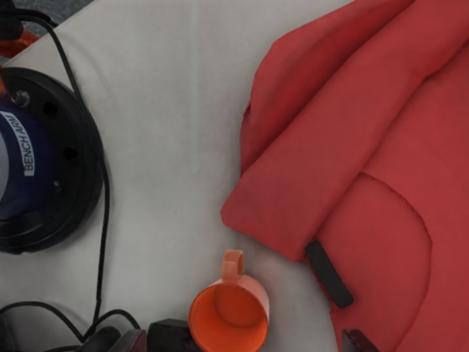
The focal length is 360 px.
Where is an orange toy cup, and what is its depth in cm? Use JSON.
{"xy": [232, 324], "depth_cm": 29.4}
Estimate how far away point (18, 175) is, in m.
0.260
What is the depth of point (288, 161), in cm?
25.4
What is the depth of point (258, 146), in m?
0.260
